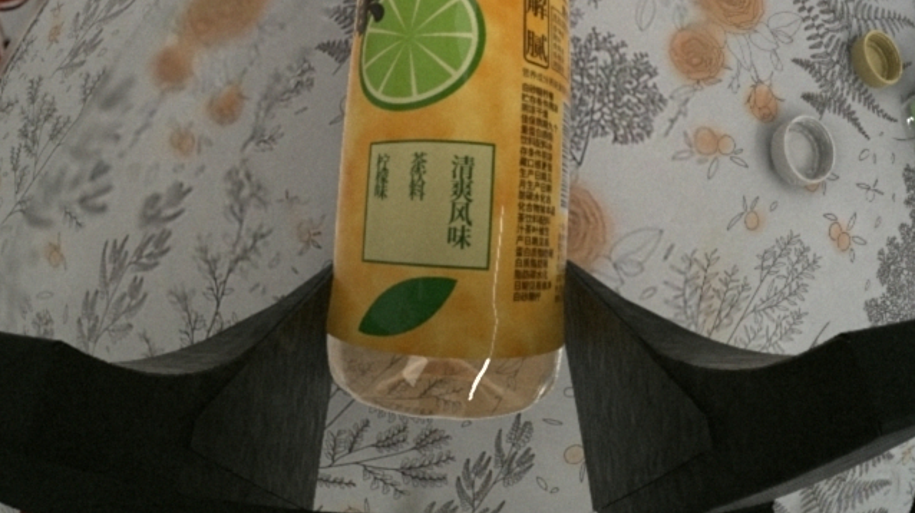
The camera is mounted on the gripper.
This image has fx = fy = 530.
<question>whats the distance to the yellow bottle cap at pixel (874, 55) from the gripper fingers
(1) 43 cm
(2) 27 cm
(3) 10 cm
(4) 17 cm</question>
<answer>2</answer>
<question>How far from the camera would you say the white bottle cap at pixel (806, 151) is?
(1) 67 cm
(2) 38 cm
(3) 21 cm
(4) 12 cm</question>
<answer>3</answer>
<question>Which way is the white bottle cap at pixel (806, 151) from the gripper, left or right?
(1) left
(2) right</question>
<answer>2</answer>
